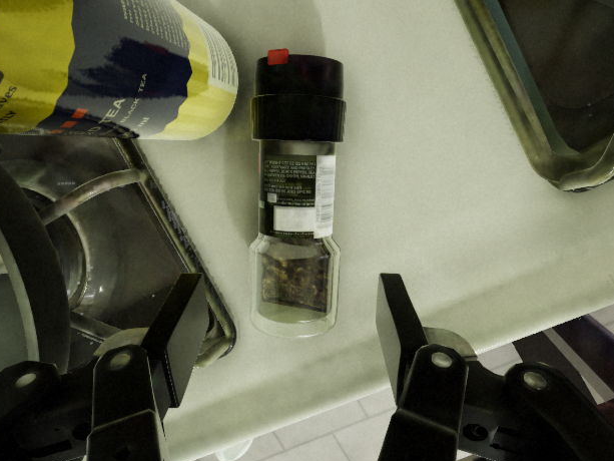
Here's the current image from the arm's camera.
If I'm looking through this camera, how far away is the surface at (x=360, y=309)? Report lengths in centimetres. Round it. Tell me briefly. The surface at (x=360, y=309) is at a depth of 21cm.
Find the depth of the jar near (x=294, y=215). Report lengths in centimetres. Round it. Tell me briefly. From the lens, the jar near (x=294, y=215) is about 17cm away.
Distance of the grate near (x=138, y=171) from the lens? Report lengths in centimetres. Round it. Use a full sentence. The distance from the camera to the grate near (x=138, y=171) is 21cm.
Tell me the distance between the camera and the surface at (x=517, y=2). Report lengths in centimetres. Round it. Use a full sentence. The z-distance from the camera to the surface at (x=517, y=2) is 19cm.
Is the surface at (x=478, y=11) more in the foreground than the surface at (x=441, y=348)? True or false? false
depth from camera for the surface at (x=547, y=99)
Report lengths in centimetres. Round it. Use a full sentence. From the viewpoint of this photo, the surface at (x=547, y=99) is 19cm away.
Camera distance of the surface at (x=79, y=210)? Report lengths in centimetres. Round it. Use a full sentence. The range from the camera to the surface at (x=79, y=210) is 25cm.
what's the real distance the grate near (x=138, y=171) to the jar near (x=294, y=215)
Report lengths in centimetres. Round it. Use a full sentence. Measured point to point, the grate near (x=138, y=171) and the jar near (x=294, y=215) are 9cm apart.
